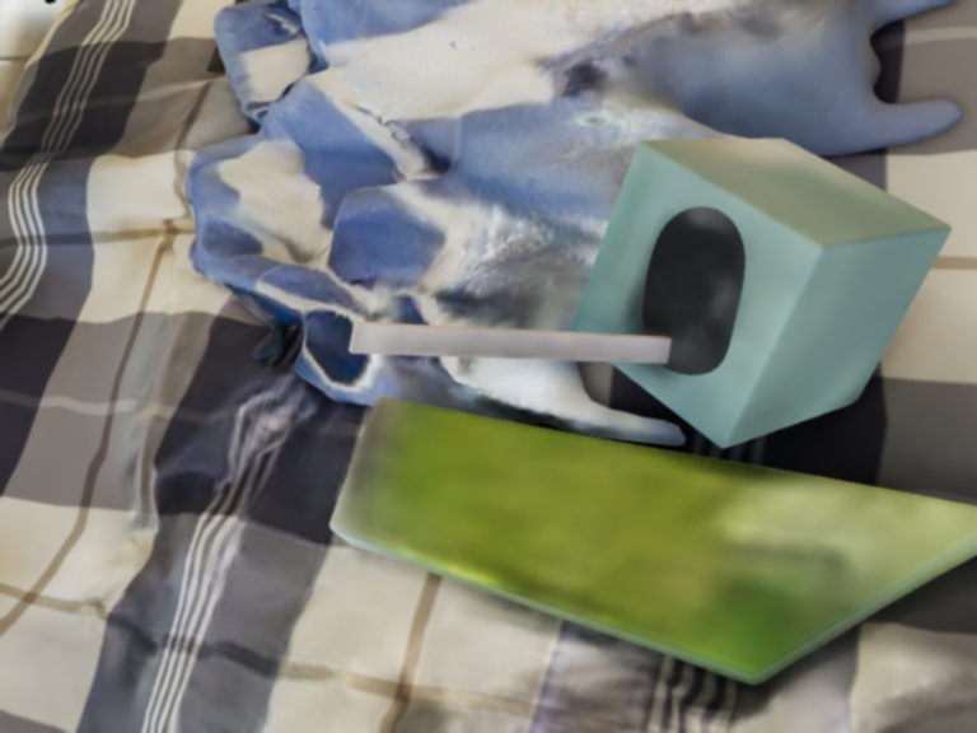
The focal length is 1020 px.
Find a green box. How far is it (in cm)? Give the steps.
Pixel: (690, 532)
Edge pixels: (338, 498), (896, 600)
Span in the image = √((896 - 338)² + (600 - 498)²) = 567 px
Physical span ≈ 29.7 cm
Depth = focal length × physical span / span in the image = 1020 × 29.7 / 567 = 53.4 cm
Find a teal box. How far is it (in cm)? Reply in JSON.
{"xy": [721, 317], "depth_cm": 47.3}
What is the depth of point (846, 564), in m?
0.483
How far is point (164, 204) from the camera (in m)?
0.811
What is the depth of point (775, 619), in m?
0.481
